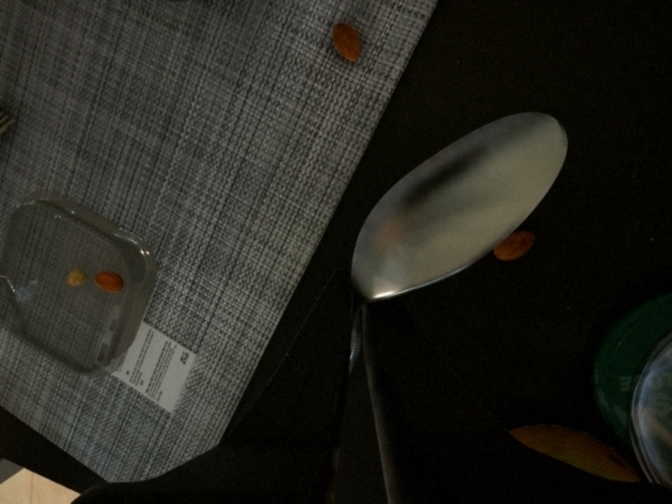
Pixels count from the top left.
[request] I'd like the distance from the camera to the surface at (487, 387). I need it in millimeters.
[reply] Roughly 240 mm.
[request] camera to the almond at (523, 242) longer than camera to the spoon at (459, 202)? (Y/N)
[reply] Y.
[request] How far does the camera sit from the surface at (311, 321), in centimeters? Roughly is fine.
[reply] Roughly 10 cm.
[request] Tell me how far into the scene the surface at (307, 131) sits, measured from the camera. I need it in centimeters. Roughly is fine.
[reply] Roughly 24 cm.
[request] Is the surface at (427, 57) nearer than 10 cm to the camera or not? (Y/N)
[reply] N.
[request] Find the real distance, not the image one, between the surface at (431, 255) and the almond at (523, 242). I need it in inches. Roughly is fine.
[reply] Roughly 6 in.
